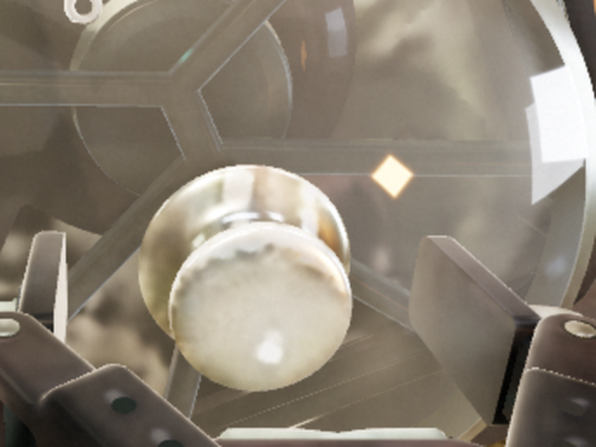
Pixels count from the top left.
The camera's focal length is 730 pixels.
Q1. How far does the spot at pixel (222, 172) lie from the point of view of this shot, in cm? A rough figure will do. Number only.
A1. 17

Q2. Would the spot at pixel (168, 409) be farther from the viewpoint than the spot at pixel (347, 250)?
A2. no

Q3. the depth at the spot at pixel (584, 394), in cm? A rough figure will do. Number only.
A3. 11

Q4. Now find how far the spot at pixel (584, 394) is from the spot at pixel (222, 172). Give it in cm. A rough figure will do. Number only.
A4. 8

